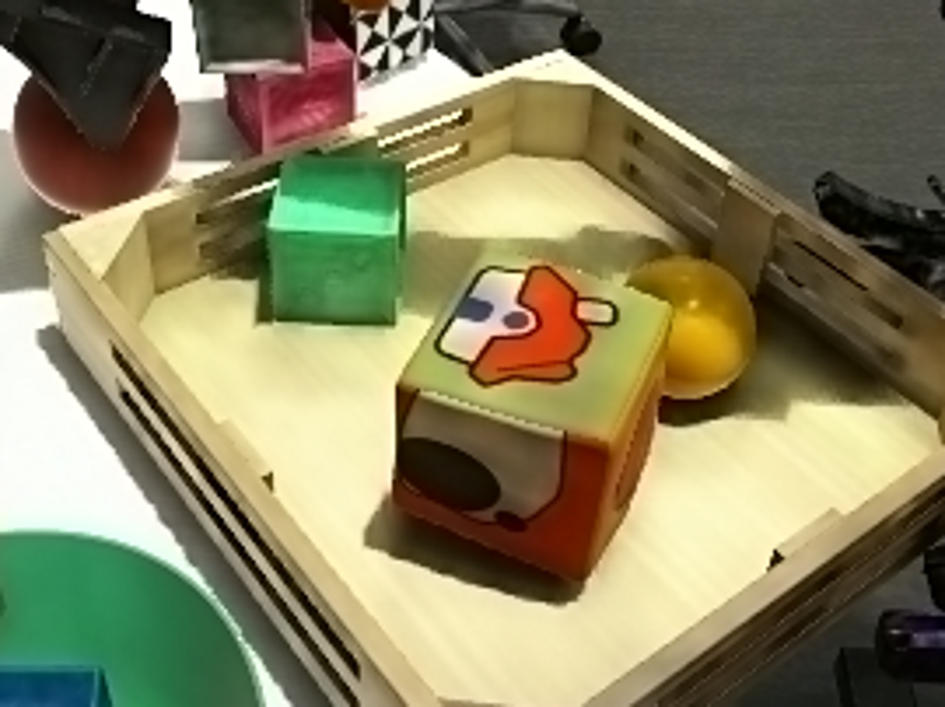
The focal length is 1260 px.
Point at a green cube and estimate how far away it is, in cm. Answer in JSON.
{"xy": [355, 246], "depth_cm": 53.1}
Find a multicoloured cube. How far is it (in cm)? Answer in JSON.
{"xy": [544, 411], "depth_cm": 41.3}
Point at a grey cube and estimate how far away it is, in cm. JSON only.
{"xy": [236, 19], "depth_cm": 60.5}
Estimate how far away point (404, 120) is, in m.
0.60
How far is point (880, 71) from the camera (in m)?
2.24
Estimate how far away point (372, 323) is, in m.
0.55
